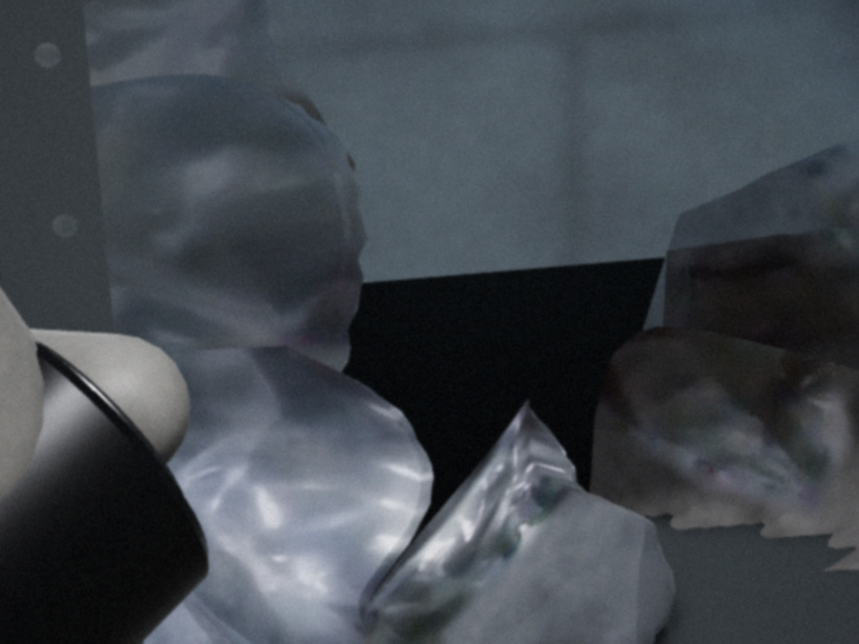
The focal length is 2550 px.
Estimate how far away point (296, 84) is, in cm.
107.8
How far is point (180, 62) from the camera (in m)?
1.069
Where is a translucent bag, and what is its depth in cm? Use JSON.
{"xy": [791, 444], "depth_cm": 106.1}
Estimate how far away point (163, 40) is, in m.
1.069
